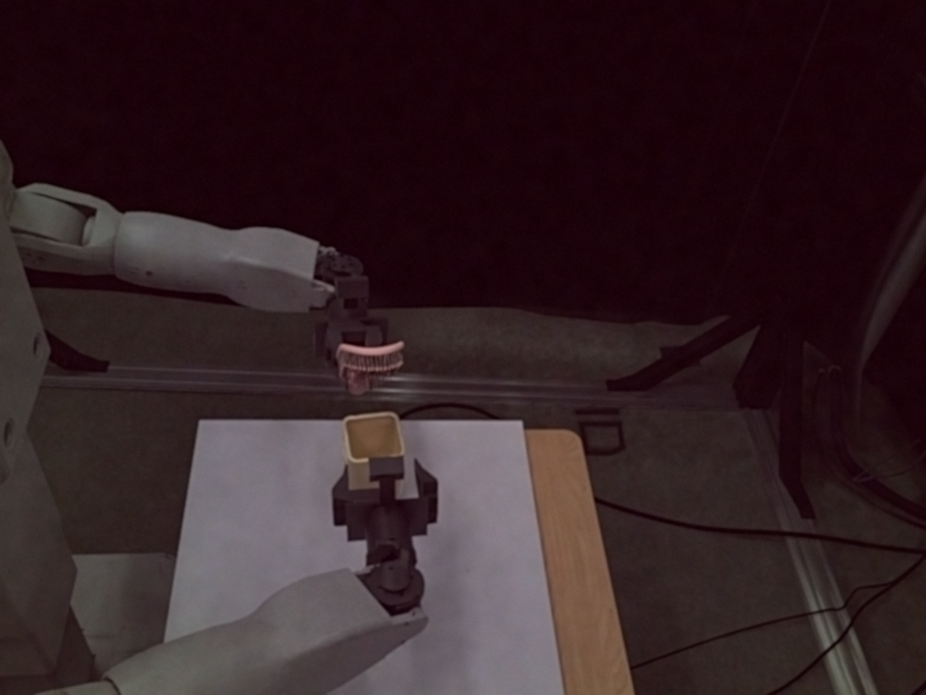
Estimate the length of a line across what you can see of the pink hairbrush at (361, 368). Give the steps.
True span ≈ 7.2 cm
Edge pixels: (340, 370), (398, 367)
Span in pixels = √((398 - 340)² + (370 - 367)²) = 58 px
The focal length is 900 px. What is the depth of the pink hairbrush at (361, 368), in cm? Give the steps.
Depth = focal length · true span / span in pixels = 900 · 7.2 / 58 = 111.7 cm
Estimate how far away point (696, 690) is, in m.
1.812
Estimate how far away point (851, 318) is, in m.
2.396
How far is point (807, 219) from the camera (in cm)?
233.8
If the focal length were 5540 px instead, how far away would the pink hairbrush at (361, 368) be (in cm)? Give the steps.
Depth = focal length · true span / span in pixels = 5540 · 7.2 / 58 = 687.7 cm
